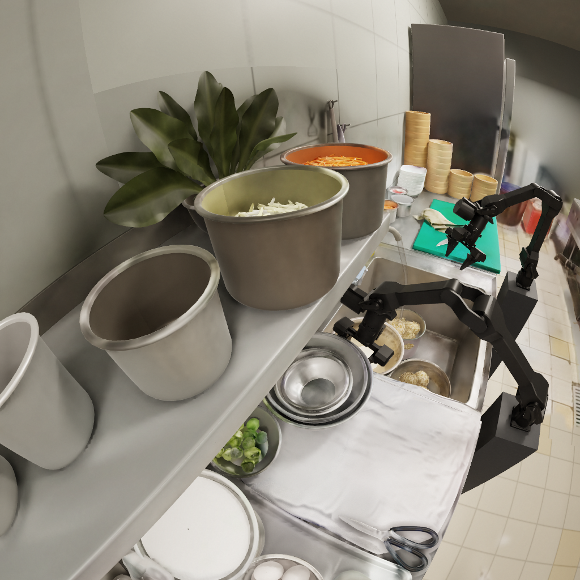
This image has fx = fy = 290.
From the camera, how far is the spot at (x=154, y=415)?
0.208 metres

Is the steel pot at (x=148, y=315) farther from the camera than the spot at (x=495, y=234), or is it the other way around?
the spot at (x=495, y=234)

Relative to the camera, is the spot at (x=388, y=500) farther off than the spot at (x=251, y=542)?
yes

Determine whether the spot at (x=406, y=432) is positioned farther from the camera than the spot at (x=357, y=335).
no

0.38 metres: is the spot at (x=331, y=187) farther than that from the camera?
no

